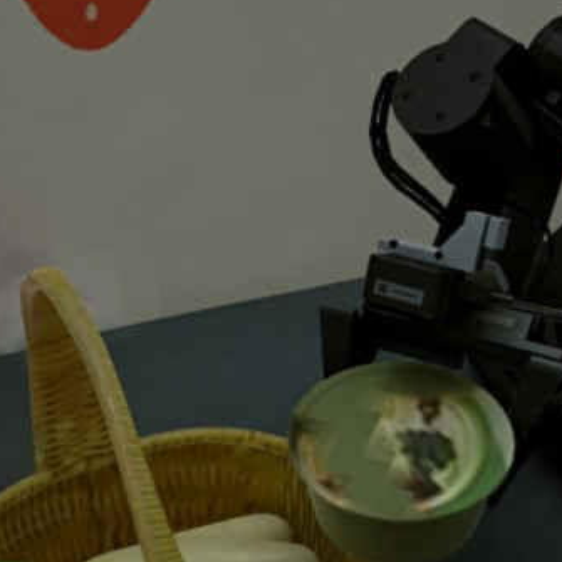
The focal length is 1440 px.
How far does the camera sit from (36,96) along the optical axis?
984mm

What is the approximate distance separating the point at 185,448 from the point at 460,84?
28.4cm

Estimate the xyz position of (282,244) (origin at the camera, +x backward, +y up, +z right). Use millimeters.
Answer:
(-1137, 29, 1)

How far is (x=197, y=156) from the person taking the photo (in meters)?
1.060

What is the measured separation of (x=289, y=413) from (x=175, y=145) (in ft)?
0.691

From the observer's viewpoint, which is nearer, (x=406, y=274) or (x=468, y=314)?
(x=406, y=274)

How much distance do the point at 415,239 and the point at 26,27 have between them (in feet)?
1.264

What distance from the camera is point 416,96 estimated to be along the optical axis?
74.9 cm

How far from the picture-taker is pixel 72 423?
2.747ft

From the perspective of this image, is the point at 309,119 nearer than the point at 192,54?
No

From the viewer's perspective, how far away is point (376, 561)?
0.726 meters

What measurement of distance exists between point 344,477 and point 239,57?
41.0 cm

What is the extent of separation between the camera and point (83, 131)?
1013 mm

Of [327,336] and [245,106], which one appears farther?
[245,106]

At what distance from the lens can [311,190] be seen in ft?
3.662

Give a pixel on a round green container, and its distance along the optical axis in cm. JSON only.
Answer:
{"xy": [410, 494], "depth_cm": 70.0}

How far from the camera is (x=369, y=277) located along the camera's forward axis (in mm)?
711

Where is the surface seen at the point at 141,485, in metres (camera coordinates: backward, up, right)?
(-0.603, -0.086, -0.058)
